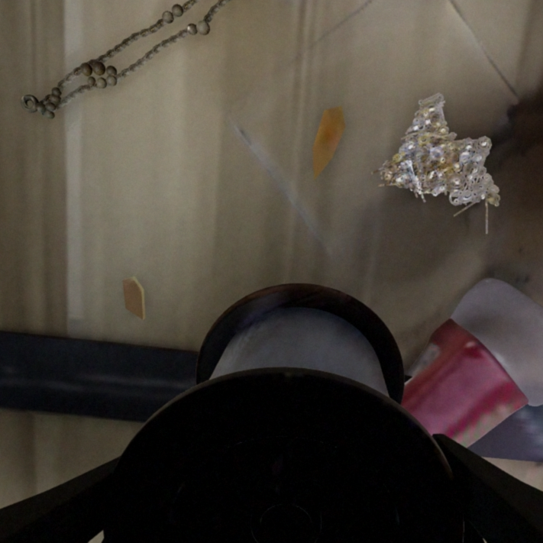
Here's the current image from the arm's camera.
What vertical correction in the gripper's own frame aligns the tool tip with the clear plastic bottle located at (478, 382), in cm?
Shift 1.2 centimeters down.
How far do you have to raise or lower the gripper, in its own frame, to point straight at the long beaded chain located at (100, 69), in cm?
You'd move 11.9 centimeters up.
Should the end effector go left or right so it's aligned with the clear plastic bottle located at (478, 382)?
My answer: right.
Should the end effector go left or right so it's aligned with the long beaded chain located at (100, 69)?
My answer: left.
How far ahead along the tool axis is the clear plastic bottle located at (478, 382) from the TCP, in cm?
About 6.1 centimeters along the axis.
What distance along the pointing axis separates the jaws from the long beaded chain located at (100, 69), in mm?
About 129 millimeters along the axis.
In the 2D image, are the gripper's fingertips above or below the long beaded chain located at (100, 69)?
In the 2D image, the gripper's fingertips are below the long beaded chain located at (100, 69).
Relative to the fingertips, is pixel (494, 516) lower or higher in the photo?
In the photo, pixel (494, 516) appears lower than the fingertips.
